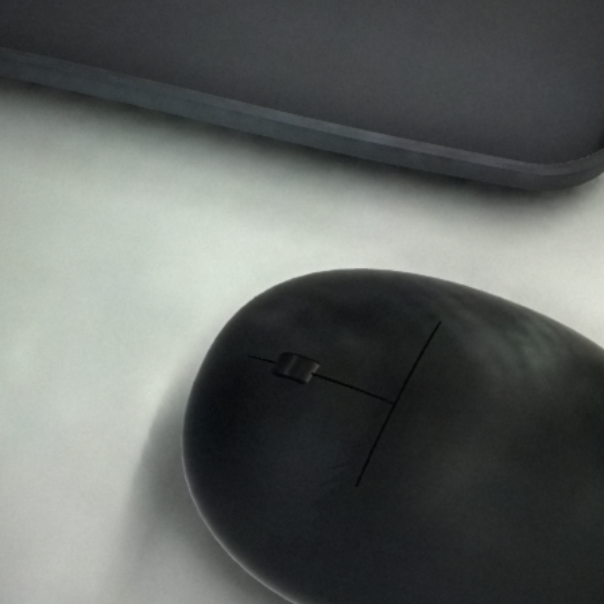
Judging by eye, the spot at x=538, y=503 is forty-six centimetres from the camera.
The spot at x=538, y=503 and the spot at x=576, y=583 are two centimetres apart.
From the viewpoint of this photo, the spot at x=576, y=583 is forty-seven centimetres away.
Between the spot at x=557, y=527 and the spot at x=372, y=45, the lens is nearest to the spot at x=557, y=527.
The spot at x=41, y=2 lies at roughly fifty-seven centimetres from the camera.
Measured point to point, the spot at x=588, y=175 and the spot at x=41, y=2 are seventeen centimetres apart.
In this image, the depth of the spot at x=588, y=175 is roughly fifty-two centimetres.
In this image, the depth of the spot at x=283, y=251 is roughly fifty-four centimetres.
